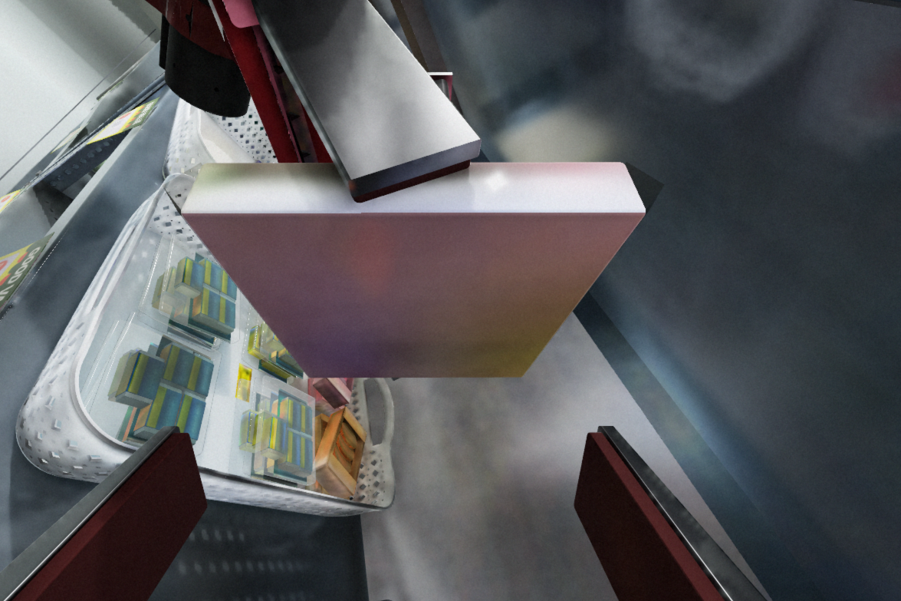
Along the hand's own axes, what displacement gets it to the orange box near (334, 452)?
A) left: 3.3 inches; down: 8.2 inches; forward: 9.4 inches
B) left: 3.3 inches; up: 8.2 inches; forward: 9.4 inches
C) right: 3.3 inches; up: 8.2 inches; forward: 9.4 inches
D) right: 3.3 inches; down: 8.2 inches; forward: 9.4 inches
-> A
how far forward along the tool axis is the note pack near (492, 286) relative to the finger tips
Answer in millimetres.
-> 10 millimetres
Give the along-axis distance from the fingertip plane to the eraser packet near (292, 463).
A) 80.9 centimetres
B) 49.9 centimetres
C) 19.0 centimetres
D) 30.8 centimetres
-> C
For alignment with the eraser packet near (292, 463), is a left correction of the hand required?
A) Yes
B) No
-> A
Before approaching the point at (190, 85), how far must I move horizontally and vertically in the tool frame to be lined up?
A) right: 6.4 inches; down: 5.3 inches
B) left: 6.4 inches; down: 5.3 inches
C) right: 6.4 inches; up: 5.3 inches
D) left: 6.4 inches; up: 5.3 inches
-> D
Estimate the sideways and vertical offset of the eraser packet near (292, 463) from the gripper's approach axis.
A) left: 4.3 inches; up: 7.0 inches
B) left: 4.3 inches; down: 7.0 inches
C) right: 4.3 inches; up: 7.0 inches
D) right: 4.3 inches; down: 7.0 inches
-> B
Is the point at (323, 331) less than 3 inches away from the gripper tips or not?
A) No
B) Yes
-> B
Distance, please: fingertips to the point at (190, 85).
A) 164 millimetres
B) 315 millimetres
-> B
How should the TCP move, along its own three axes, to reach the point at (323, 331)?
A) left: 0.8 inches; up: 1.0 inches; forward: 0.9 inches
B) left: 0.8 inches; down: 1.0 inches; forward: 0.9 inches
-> A
